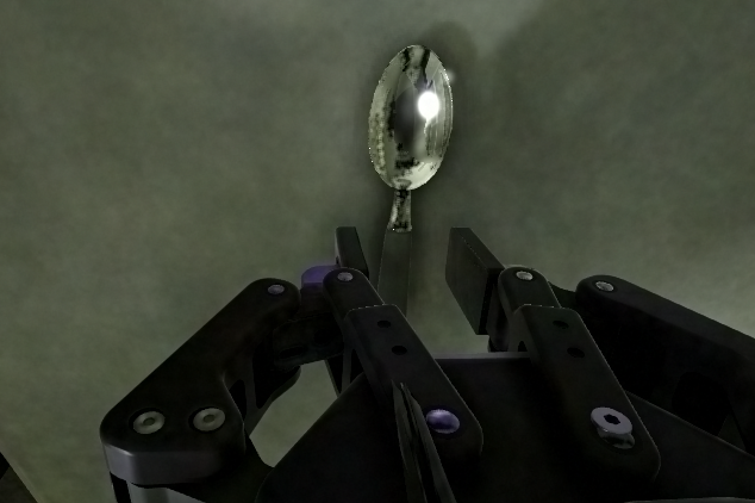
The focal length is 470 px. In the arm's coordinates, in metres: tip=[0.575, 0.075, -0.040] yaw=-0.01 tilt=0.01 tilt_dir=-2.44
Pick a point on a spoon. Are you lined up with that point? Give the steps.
Spoon: at (399, 157)
Where the gripper would land: (394, 234)
Error right in the image ≈ 0.002 m
Error up in the image ≈ 0.028 m
Image right, in the arm's axes = (cos(yaw), sin(yaw)) = (cos(-0.01), sin(-0.01)) = (1.000, -0.010)
Image up, in the arm's axes = (-sin(yaw), cos(yaw)) = (0.010, 1.000)
Move = error right × image right + error up × image up = 0.002 × (1.000, -0.010) + 0.028 × (0.010, 1.000) = (0.002, 0.028) m
Target = tip + move = (0.575, 0.075) + (0.002, 0.028) = (0.577, 0.103) m
Distance to move = √(0.002² + 0.028²) = 0.028 m
Lined up (within 0.02 m)? 0.028 ≥ 0.02, so no
